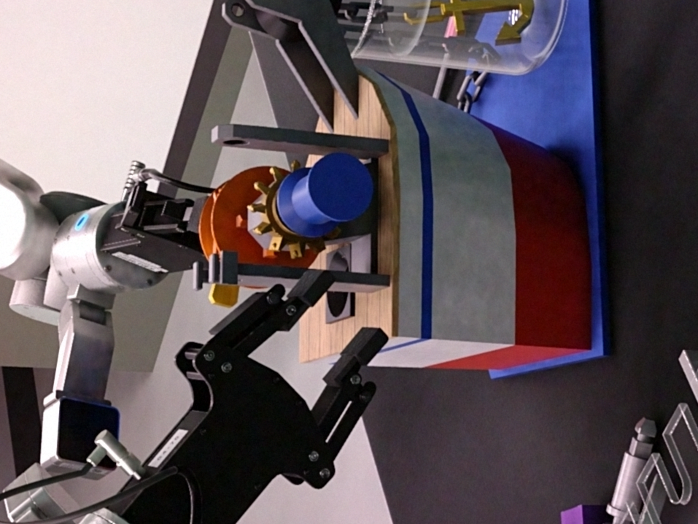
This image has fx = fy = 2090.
Quick one: the blue cylinder at <320, 209> nearer the lens than the chain at <475, 76>? Answer in JSON. Answer: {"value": true}
Quick one: the spot at pixel <539, 108> nearer the lens than the spot at pixel <336, 171>? Answer in JSON. Answer: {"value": false}
What's the 3D distance the spot at pixel <513, 321> to the chain at <475, 76>? Report lengths in cm. Answer in JSON. Answer: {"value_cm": 21.4}
